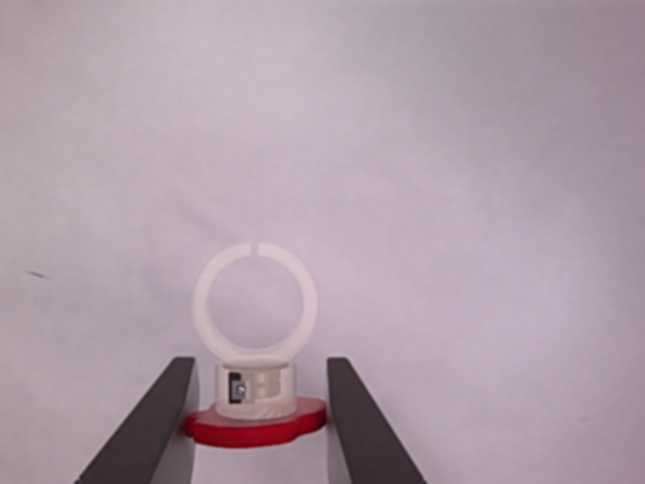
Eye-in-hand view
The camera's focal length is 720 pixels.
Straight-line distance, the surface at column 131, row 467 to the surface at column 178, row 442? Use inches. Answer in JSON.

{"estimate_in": 0.5}

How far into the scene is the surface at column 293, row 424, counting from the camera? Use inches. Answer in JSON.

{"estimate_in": 4.7}

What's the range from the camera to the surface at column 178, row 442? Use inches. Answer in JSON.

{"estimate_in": 4.7}

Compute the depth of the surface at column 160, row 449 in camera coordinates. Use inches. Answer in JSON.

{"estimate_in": 4.3}

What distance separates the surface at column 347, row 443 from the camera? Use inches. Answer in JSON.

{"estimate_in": 4.4}

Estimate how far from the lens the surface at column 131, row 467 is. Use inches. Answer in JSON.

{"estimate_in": 4.2}

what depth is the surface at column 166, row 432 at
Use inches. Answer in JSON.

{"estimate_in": 4.5}

